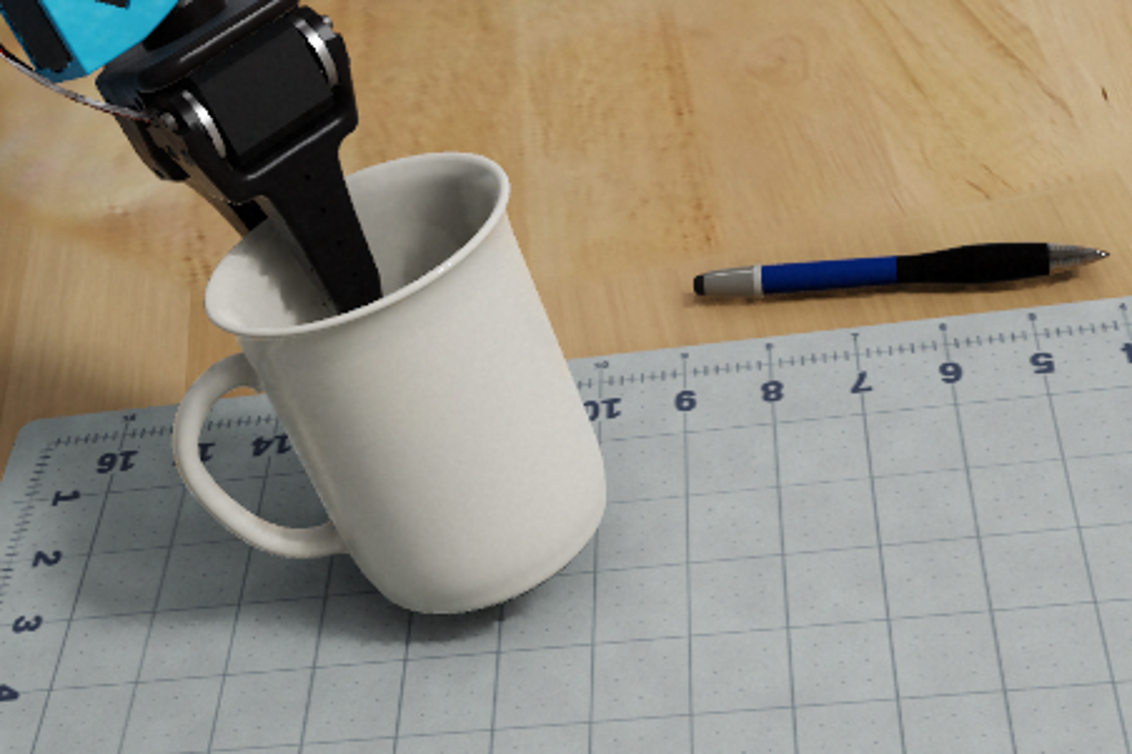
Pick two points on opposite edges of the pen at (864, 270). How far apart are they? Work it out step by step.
True size: about 12.2 cm
Opposite edges: (694, 280), (1106, 256)
Size in pixels = sqrt((1106 - 694)^2 + (280 - 256)^2) = 413 px
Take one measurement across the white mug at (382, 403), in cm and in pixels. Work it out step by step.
True size: about 10.1 cm
Opposite edges: (179, 473), (558, 343)
Size in pixels = sqrt((558 - 179)^2 + (473 - 343)^2) = 401 px
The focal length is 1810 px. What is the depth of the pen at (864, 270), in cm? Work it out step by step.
Depth = focal length * true size / size in pixels = 1810 * 12.2 / 413 = 53.5 cm
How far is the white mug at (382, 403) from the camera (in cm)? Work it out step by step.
Depth = focal length * true size / size in pixels = 1810 * 10.1 / 401 = 45.6 cm
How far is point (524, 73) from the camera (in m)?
0.68
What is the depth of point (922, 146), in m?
0.60
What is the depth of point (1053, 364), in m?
0.51
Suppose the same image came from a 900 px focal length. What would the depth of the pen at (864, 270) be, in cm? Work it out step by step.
Depth = focal length * true size / size in pixels = 900 * 12.2 / 413 = 26.6 cm
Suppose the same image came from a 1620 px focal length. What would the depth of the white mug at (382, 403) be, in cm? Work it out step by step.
Depth = focal length * true size / size in pixels = 1620 * 10.1 / 401 = 40.8 cm
